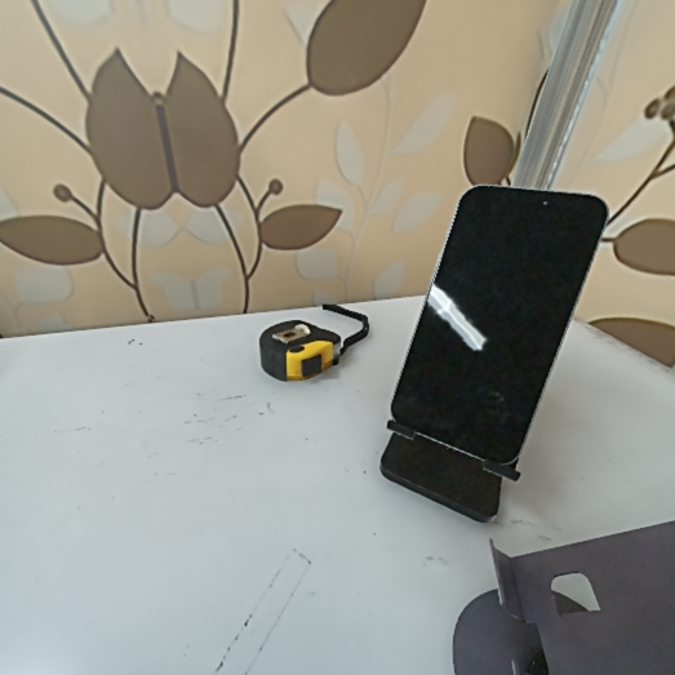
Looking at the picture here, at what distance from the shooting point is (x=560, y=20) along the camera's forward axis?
41.7 cm

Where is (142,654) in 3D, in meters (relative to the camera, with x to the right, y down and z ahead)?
(-0.087, 0.139, 0.134)

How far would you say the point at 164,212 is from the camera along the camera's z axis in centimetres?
37.2

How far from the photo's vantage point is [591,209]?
0.181 m

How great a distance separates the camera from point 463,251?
0.198m

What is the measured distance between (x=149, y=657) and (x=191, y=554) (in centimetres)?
4.2

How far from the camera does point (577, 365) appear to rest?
347mm

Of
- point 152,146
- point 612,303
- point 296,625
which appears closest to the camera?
point 296,625

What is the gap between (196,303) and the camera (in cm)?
44.0

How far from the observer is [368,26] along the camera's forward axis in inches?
13.88

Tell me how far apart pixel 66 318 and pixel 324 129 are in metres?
0.395

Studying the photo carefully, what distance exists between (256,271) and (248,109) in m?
0.181

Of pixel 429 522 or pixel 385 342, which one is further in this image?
pixel 385 342

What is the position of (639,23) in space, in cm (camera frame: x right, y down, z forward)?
(29.9, -31.7, 38.2)

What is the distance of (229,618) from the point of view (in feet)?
0.488

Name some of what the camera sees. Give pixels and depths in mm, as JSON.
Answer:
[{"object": "black phone stand", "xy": [427, 469], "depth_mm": 220}]

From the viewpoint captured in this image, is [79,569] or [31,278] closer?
[79,569]

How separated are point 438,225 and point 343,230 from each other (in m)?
0.143
